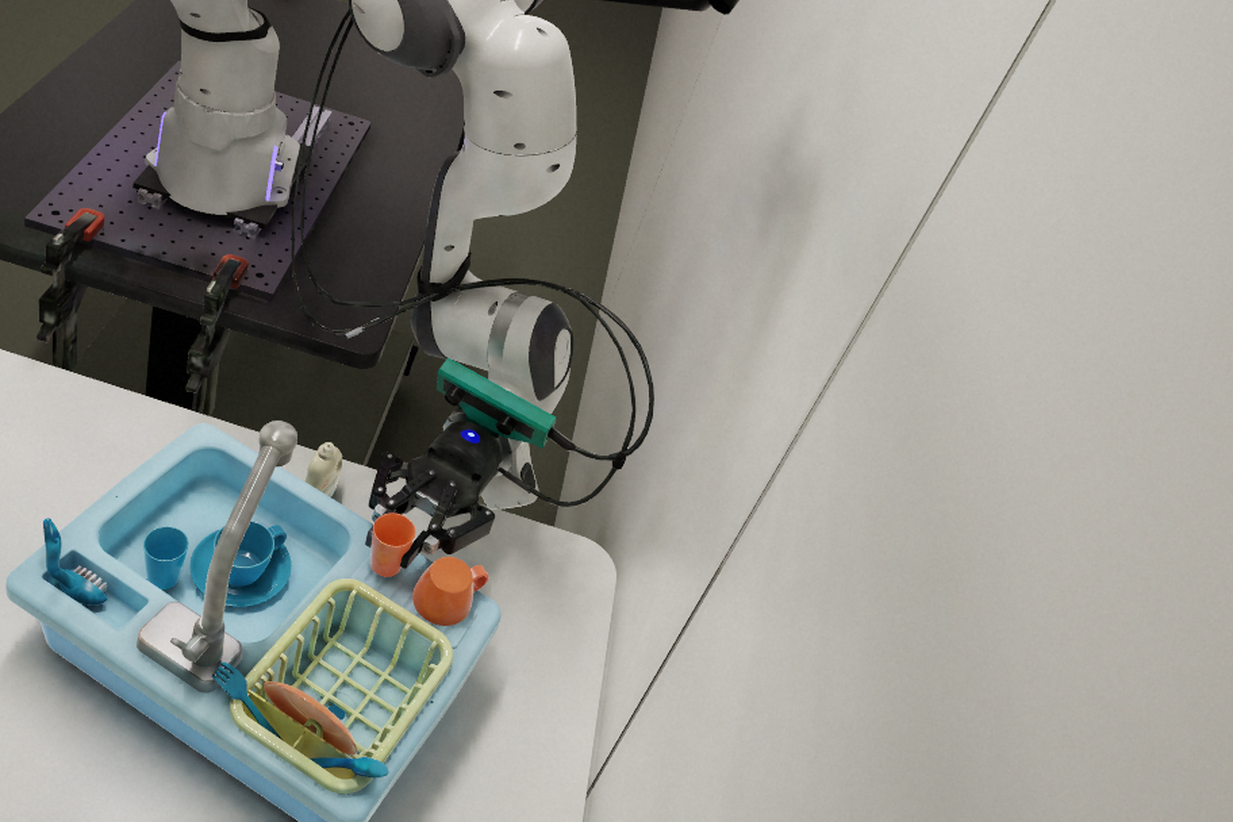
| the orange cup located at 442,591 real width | 56 millimetres |
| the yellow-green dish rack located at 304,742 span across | 141 millimetres |
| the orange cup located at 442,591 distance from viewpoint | 1032 millimetres |
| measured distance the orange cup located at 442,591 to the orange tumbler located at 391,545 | 82 millimetres |
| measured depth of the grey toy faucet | 909 millimetres |
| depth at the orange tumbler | 1084 millimetres |
